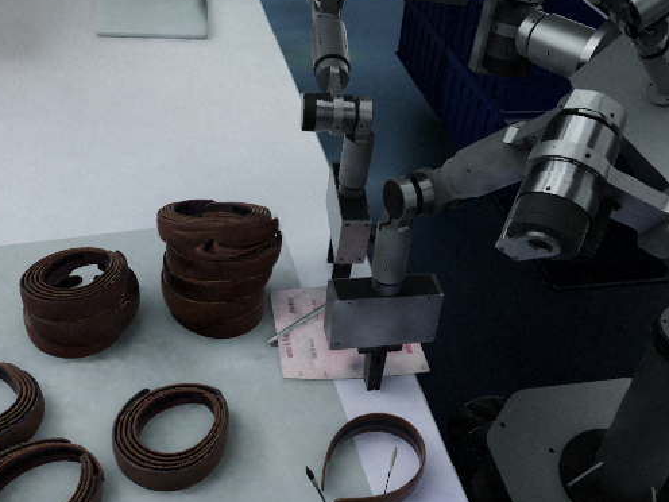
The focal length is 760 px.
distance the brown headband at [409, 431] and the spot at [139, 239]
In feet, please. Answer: 1.9 feet.
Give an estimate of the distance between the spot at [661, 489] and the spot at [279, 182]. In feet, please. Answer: 3.1 feet.
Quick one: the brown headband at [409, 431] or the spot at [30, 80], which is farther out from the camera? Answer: The spot at [30, 80].
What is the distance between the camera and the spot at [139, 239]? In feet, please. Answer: 4.2 feet.
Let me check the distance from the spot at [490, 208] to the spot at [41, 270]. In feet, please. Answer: 6.6 feet.
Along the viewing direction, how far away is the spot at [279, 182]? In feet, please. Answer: 4.8 feet.
